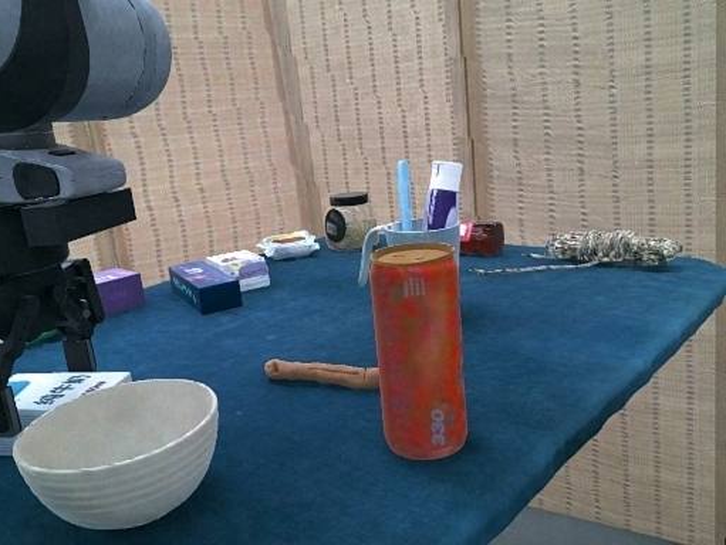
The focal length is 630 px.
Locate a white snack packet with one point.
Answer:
(280, 249)

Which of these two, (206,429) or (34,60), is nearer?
(34,60)

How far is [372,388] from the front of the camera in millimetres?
531

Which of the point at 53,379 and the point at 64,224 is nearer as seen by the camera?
the point at 64,224

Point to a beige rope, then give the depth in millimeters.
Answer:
[590, 244], 846 millimeters

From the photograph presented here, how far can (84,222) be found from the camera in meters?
0.429

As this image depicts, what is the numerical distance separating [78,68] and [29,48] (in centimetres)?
2.8

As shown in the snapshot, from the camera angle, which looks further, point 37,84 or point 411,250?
point 411,250

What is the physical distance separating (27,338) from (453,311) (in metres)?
0.313

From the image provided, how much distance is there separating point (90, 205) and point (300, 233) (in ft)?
2.165

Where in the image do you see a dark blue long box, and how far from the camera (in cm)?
[215,290], 79.0 cm

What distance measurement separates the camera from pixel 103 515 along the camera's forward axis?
34.3 centimetres

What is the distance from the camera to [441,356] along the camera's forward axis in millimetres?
399

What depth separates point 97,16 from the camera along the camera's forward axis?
347mm

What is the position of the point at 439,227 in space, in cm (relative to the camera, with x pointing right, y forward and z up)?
(8.2, 67.2, 4.8)

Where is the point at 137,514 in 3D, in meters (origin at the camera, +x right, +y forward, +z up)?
(-0.125, 0.350, -0.134)

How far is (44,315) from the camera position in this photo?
1.582ft

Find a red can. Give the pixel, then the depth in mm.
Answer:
[421, 325], 391 mm

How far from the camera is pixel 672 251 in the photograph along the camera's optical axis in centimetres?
78.5

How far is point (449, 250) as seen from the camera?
41.7 cm

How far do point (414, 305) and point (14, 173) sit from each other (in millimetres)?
273
